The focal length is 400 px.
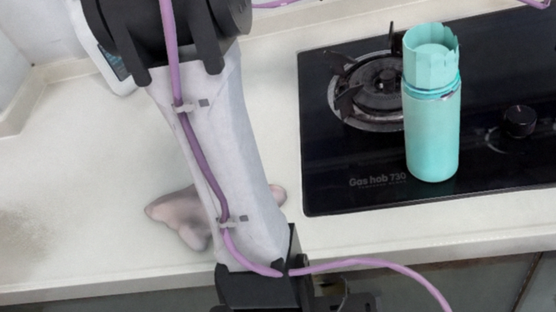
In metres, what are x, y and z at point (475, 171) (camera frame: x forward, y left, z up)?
(0.573, -0.278, -0.022)

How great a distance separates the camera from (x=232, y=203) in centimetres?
31.7

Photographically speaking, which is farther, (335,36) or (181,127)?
(335,36)

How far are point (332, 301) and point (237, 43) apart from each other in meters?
0.32

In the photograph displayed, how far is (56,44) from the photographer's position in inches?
39.02

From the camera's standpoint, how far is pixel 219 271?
0.36 m

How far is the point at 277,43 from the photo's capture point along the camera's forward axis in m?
0.92

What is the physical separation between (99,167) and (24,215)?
157mm

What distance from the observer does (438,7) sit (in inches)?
33.56

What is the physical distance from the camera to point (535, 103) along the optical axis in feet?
2.04

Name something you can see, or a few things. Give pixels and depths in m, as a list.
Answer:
- teal thermos flask (426, 128): 0.499 m

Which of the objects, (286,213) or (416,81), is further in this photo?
(286,213)

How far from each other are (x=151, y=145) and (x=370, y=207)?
1.473 ft

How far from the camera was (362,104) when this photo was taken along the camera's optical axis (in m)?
0.69

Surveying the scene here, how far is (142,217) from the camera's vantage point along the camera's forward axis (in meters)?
0.68

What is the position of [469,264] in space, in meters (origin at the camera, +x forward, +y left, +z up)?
(0.623, -0.291, -0.165)

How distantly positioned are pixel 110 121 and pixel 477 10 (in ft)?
2.64
